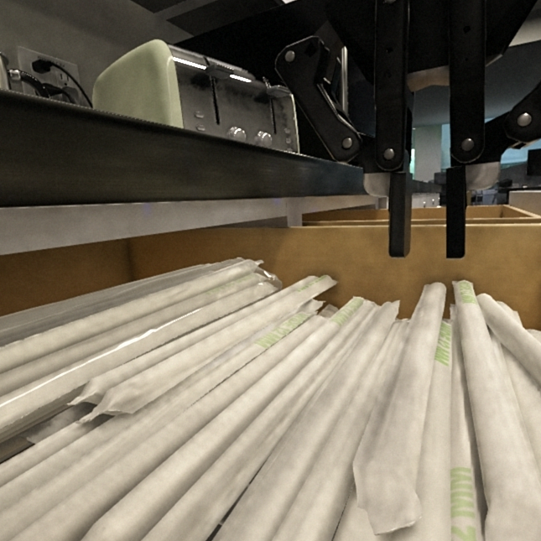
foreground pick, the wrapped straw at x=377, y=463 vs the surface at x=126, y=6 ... the wrapped straw at x=377, y=463
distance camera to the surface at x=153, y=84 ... 446 mm
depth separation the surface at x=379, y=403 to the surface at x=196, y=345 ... 57 mm
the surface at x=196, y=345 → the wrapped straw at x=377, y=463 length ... 110 mm
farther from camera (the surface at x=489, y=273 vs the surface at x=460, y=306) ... the surface at x=489, y=273
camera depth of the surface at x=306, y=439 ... 116 mm
